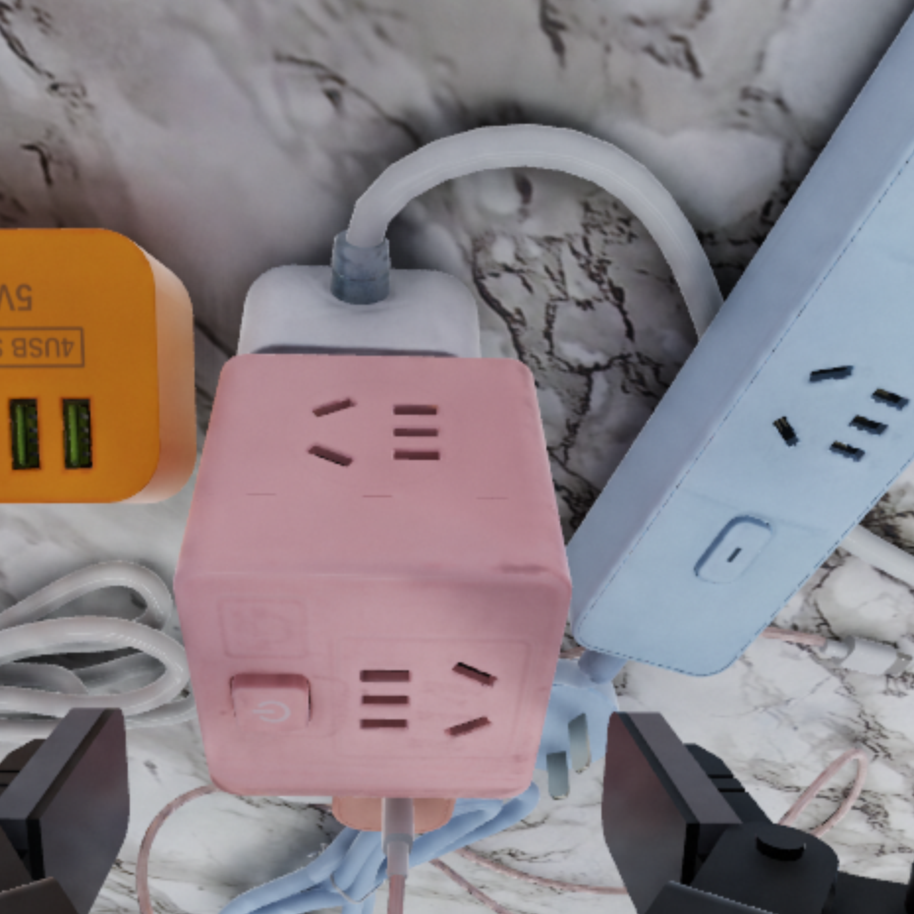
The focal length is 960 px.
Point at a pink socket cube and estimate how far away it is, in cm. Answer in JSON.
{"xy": [394, 616], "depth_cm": 14.5}
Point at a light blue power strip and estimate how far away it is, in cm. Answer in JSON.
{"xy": [903, 201], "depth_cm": 16.0}
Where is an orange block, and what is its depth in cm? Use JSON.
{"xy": [63, 384], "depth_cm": 17.4}
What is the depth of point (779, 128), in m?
0.182
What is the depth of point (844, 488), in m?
0.199
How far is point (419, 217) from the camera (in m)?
0.194
